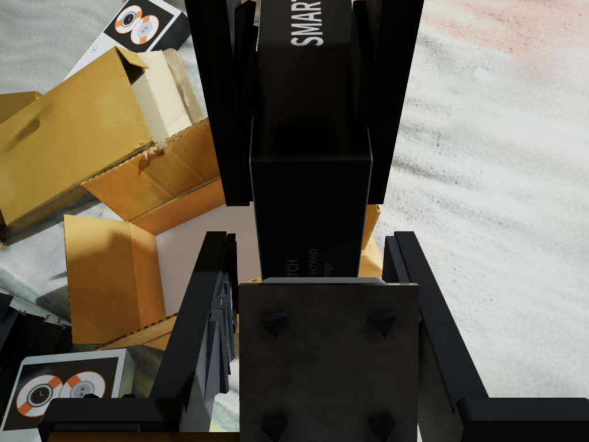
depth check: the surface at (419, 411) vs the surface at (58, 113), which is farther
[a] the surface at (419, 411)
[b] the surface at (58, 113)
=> [b]
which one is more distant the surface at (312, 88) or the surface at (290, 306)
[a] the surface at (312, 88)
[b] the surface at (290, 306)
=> [a]
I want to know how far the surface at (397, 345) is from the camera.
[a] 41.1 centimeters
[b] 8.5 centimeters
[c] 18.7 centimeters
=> [b]
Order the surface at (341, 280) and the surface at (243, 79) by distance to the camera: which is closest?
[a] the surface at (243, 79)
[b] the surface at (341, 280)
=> [b]
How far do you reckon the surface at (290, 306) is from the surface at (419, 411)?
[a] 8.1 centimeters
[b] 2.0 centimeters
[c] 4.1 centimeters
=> [a]
